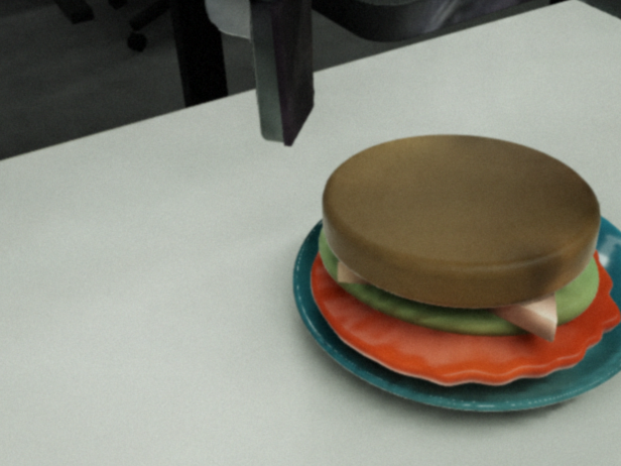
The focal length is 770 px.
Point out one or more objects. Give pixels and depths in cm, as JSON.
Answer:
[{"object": "toy patty", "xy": [502, 226], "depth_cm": 18.0}]

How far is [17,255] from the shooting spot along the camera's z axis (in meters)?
0.25

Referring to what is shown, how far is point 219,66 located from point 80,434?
4.604 ft

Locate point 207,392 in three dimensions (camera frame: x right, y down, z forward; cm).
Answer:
(-2.7, 4.2, 20.2)

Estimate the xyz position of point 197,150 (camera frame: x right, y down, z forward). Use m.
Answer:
(-0.044, -0.032, 0.299)

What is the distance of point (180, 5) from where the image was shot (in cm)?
142.9

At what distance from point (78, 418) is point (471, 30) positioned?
0.27m

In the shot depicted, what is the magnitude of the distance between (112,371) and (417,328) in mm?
85

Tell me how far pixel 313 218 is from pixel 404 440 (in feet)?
0.31

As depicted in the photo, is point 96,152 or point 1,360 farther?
point 96,152

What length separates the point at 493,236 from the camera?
0.18 metres

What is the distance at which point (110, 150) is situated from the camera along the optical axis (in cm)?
30.2

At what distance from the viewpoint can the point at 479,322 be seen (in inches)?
7.16

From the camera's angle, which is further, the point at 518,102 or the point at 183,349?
the point at 518,102

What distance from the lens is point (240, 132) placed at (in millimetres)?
309

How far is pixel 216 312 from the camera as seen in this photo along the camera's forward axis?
22.6 cm

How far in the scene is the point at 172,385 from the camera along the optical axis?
0.20 metres

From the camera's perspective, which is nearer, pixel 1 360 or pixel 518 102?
pixel 1 360
